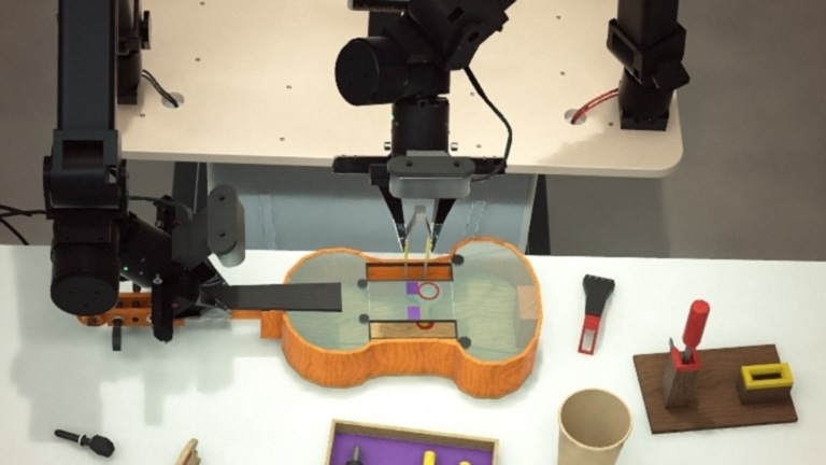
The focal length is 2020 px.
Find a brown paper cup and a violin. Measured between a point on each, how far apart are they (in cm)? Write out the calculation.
Brown paper cup: pixel (601, 433), depth ~ 196.4 cm
Violin: pixel (492, 342), depth ~ 199.5 cm
Gap across the image ~ 13.6 cm
Depth gap = 199.5 - 196.4 = 3.1 cm
Total distance = sqrt(gap across the image**2 + depth gap**2) = sqrt(13.6**2 + 3.1**2) = 13.9 cm
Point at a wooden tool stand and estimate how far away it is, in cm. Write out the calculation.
Pixel: (756, 383)
Edges: (641, 393), (793, 380)
Span in the image = sqrt((793 - 641)**2 + (393 - 380)**2) = 153 px
Physical span ~ 15.2 cm
Depth = focal length * physical span / span in the image = 2020 * 15.2 / 153 = 200.7 cm
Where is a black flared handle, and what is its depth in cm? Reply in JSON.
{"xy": [596, 297], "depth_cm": 208.0}
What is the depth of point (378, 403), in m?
2.014
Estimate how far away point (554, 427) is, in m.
2.009
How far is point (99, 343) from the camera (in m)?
2.039
